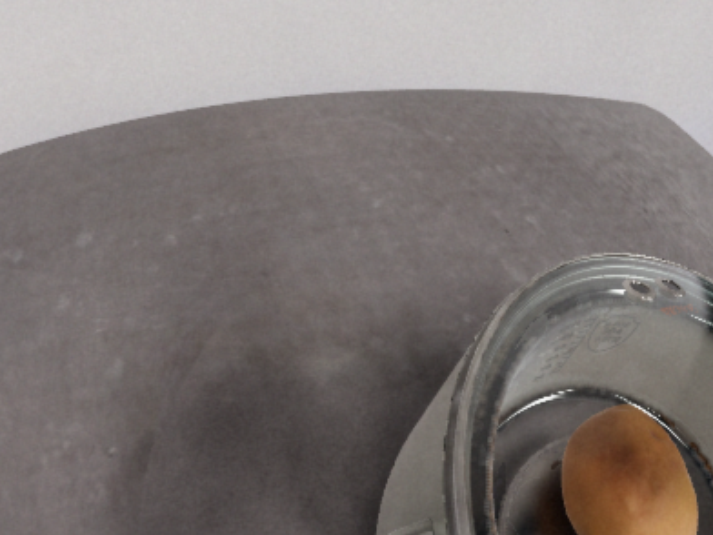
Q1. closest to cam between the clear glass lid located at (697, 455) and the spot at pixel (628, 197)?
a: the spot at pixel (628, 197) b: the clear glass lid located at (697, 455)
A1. b

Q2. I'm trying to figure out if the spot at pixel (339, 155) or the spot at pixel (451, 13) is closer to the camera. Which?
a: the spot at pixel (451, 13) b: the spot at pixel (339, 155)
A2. b

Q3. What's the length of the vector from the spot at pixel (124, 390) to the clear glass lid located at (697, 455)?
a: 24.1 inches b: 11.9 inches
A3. b

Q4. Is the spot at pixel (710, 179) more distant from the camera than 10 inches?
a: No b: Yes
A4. b

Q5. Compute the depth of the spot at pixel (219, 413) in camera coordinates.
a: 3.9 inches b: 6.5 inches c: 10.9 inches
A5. c

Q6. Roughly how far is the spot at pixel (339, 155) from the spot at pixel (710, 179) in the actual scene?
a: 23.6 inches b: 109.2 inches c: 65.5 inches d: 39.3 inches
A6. a

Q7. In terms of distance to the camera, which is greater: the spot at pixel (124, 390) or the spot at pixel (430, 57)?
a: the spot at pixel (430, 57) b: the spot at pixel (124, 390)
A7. a

